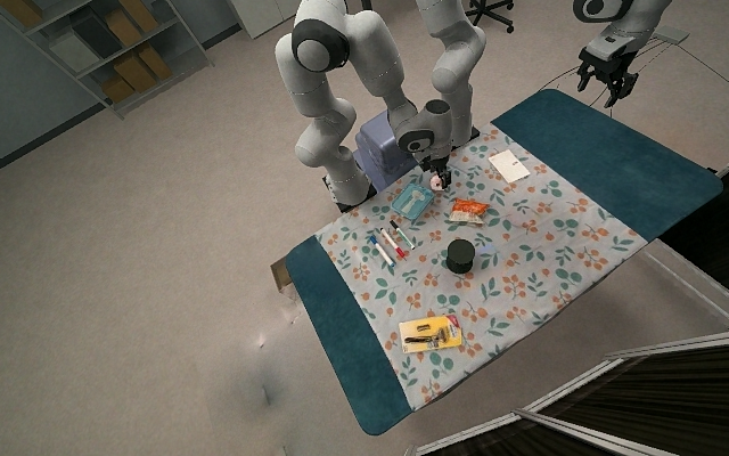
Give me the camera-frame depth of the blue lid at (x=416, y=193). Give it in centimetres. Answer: About 112.2cm
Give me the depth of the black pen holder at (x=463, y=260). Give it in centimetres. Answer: About 90.8cm
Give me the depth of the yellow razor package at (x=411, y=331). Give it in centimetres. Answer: About 93.2cm
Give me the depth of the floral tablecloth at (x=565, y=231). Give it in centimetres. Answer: About 97.7cm
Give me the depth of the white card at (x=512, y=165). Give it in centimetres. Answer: About 113.3cm
